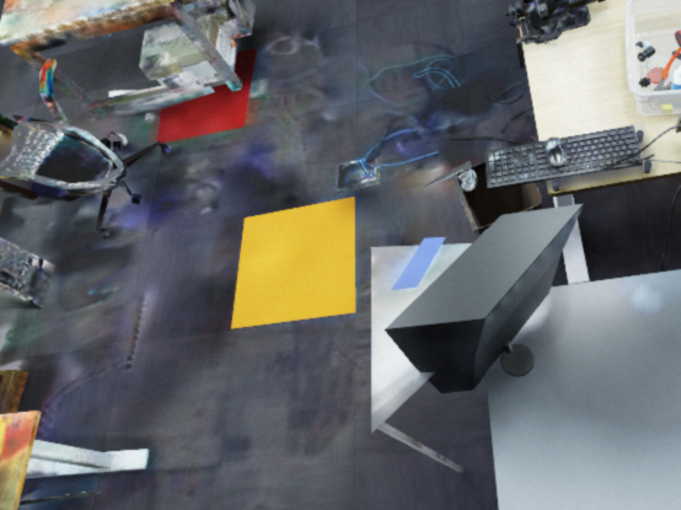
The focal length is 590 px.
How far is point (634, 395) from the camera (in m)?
1.48
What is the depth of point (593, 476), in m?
1.42
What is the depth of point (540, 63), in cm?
201.3
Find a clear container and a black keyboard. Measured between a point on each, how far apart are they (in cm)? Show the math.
Clear container: pixel (645, 11), depth ≈ 188.0 cm
Black keyboard: pixel (515, 165), depth ≈ 179.2 cm
Difference in the image plane ≈ 65.6 cm
Depth difference = 188.0 − 179.2 = 8.8 cm
Straight-line distance = √(difference in the image plane² + depth difference²) = √(65.6² + 8.8²) = 66.2 cm
